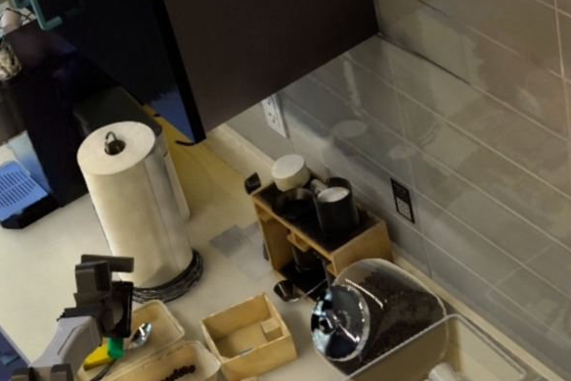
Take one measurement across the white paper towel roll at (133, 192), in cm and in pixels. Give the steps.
Actual size ≈ 31.5 cm
Edges: (109, 125), (166, 282)
Size in pixels = √((166 − 109)² + (282 − 125)²) = 167 px
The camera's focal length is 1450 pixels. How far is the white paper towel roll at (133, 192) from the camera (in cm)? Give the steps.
Distance = focal length × actual size ÷ size in pixels = 1450 × 31.5 ÷ 167 = 273.5 cm
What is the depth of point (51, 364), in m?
2.212
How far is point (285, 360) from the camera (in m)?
2.563
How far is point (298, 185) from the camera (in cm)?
258.4
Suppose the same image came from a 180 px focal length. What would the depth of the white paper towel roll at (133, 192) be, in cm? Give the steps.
Distance = focal length × actual size ÷ size in pixels = 180 × 31.5 ÷ 167 = 34.0 cm
